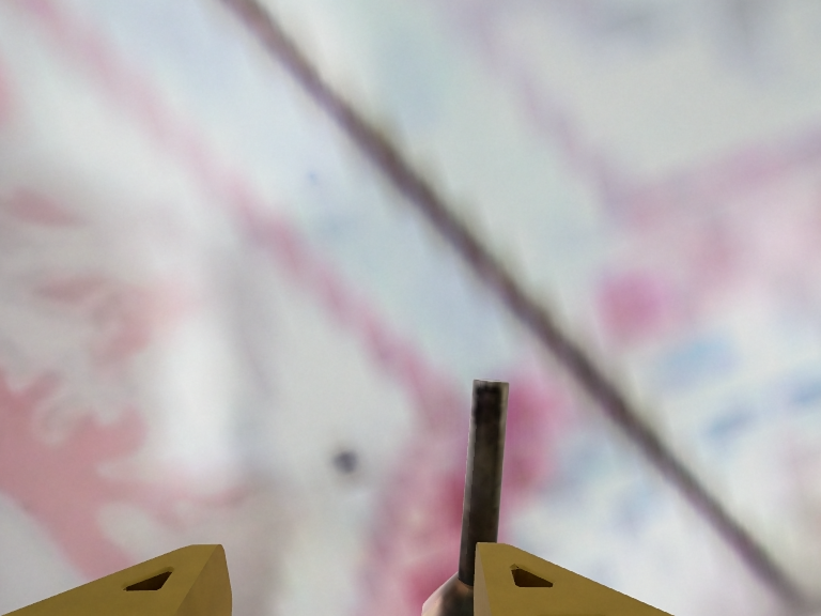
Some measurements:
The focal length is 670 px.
Query: Looking at the image, is the spot at pixel 498,425 situated on the gripper's left or right?
A. right
B. left
Result: A
Query: Report the distance the spot at pixel 498,425 lies ahead of the fingertips along the gripper's heading.
A. 7.4 centimetres
B. 5.0 centimetres
C. 11.0 centimetres
Result: B
Query: Determine whether the spot at pixel 451,587 is within 10 centimetres of the end-effector fingertips.
A. Yes
B. No
Result: A
Query: Say whether the arm needs to shift left or right to align with the spot at pixel 483,396.
A. right
B. left
Result: A
